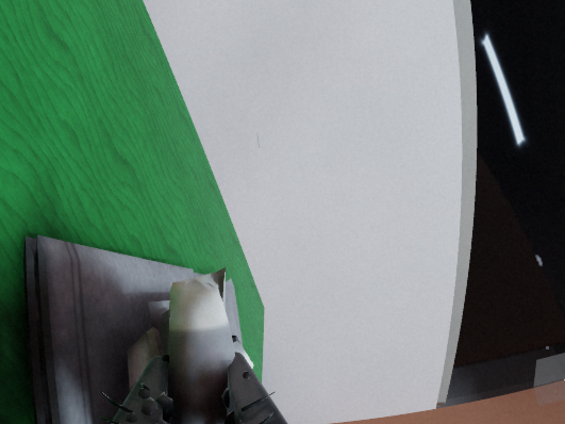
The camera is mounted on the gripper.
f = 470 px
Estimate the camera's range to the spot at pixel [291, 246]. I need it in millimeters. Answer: About 619mm.
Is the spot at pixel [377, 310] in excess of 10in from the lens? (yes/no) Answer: Yes
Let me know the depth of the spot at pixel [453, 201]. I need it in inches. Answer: Roughly 22.7in.
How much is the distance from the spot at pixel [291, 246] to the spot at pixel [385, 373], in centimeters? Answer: About 37.5cm, straight-line.
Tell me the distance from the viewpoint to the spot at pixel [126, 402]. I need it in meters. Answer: It's about 0.065m away.
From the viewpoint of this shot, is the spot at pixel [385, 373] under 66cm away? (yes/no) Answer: No
